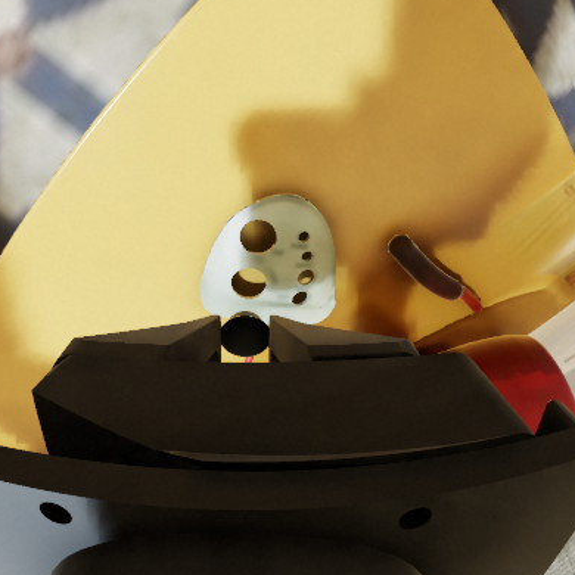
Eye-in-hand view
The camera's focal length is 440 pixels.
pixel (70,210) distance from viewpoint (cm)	16
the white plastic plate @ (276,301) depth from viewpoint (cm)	19
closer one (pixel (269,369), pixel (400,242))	pixel (269,369)
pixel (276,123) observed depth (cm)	15
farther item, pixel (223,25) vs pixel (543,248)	pixel (543,248)
